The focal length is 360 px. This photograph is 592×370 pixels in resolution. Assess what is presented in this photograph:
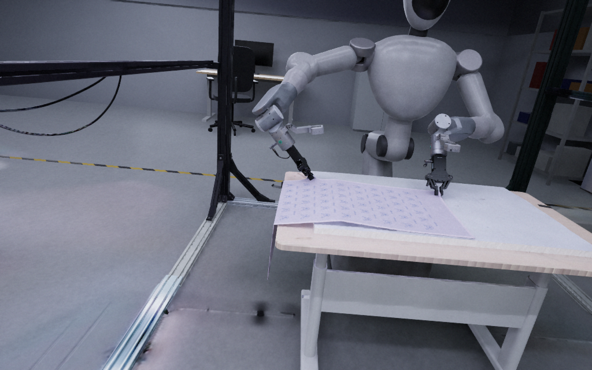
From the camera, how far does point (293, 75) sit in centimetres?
132.1

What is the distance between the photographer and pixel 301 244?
0.911 meters

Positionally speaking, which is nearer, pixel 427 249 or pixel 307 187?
pixel 427 249

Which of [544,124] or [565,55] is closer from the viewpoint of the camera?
[565,55]

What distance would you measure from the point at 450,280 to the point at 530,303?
0.918ft

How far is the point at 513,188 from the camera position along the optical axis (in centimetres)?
249.3

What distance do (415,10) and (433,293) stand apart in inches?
41.70

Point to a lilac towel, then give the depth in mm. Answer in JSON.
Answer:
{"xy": [391, 200], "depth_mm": 1183}

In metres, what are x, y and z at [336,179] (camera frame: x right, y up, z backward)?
(0.149, 0.020, -1.306)

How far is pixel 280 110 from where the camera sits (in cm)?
126.6

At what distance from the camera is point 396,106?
4.935 ft

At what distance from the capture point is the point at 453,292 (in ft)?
3.764

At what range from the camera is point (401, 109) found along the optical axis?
150.6cm

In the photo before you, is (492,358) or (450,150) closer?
(450,150)

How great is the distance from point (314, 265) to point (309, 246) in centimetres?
25.4

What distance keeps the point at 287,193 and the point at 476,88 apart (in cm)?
94.0

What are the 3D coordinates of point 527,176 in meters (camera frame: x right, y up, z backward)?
(1.583, 0.061, -2.434)

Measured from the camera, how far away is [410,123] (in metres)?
1.600
